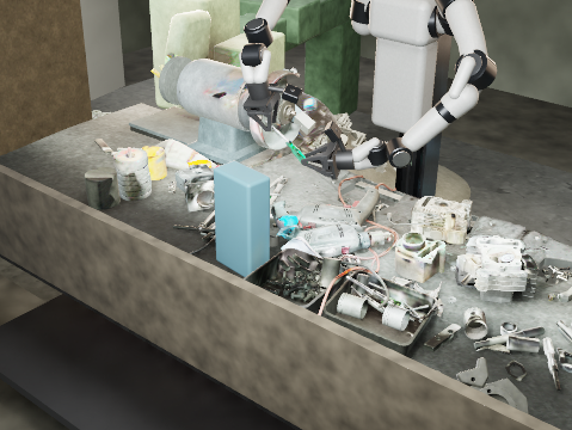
From the viewpoint of this photo, the engine cylinder block at (x=418, y=266) is 1.89 m away.
Compared with the finned engine cylinder at (x=515, y=271), point (x=67, y=190) is farther from the lens by 0.58 m.
Point (x=53, y=40) appears at a camera distance of 2.57 m.
Point (x=382, y=258) lies at roughly 2.01 m from the camera.
